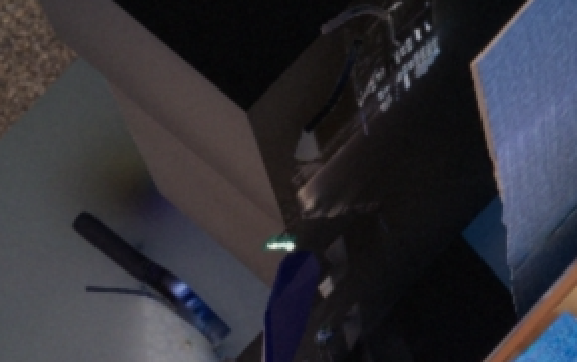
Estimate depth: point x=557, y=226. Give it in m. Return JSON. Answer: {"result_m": 1.31}
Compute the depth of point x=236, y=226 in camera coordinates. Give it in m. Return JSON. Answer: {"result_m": 1.74}
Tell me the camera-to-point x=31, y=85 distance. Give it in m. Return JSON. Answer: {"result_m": 1.92}
